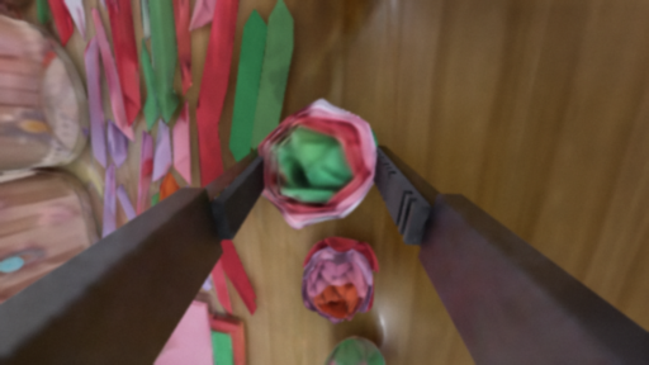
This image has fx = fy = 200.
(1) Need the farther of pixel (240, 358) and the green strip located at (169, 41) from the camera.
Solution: pixel (240, 358)
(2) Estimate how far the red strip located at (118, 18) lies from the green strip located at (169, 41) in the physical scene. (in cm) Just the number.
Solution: 4.1
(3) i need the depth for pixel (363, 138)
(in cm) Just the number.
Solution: 7.8
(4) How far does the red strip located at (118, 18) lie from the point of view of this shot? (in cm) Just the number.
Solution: 13.9
